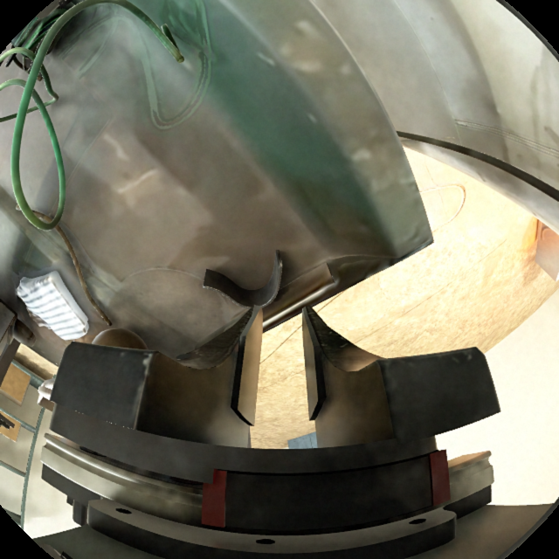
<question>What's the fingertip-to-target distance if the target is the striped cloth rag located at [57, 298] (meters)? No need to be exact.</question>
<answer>roughly 0.21 metres</answer>
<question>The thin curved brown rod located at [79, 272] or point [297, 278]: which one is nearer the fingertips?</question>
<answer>point [297, 278]</answer>
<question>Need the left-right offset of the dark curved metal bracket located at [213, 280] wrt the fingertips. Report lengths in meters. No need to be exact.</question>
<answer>left: 0.05 metres</answer>
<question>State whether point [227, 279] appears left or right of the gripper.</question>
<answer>left</answer>
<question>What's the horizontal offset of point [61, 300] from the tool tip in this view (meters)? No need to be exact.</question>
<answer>left: 0.20 metres</answer>
